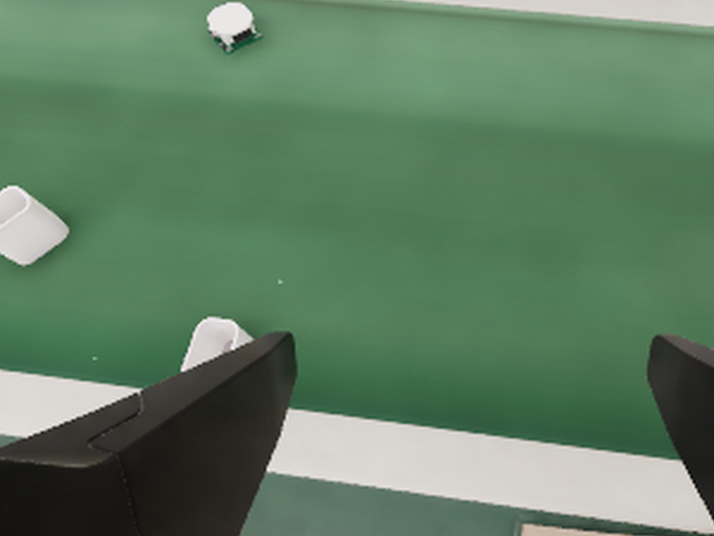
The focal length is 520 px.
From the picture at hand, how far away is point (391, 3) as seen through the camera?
50.8 cm

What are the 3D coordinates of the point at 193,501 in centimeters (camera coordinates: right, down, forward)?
(-2.1, 3.2, 7.5)

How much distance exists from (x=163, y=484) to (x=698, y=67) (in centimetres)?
52.8

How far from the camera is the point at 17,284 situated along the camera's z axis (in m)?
0.431

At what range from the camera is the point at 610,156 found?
398mm

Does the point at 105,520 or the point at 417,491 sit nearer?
the point at 105,520

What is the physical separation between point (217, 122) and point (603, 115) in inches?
13.05

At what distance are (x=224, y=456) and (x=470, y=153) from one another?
0.379m

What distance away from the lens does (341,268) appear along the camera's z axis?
0.394m

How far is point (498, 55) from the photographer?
0.461 metres

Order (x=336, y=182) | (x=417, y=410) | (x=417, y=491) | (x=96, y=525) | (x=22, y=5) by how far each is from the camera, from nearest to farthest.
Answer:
(x=96, y=525), (x=417, y=491), (x=417, y=410), (x=336, y=182), (x=22, y=5)

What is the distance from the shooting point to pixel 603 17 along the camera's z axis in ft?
1.519

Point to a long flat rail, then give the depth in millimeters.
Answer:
(500, 482), 310 millimeters

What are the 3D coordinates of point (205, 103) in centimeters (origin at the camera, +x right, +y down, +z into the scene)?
(-12.4, -14.3, 48.4)

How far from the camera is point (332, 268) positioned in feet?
1.296

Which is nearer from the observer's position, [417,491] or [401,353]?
[417,491]

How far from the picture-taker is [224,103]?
48.1 cm

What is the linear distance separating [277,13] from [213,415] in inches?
20.46
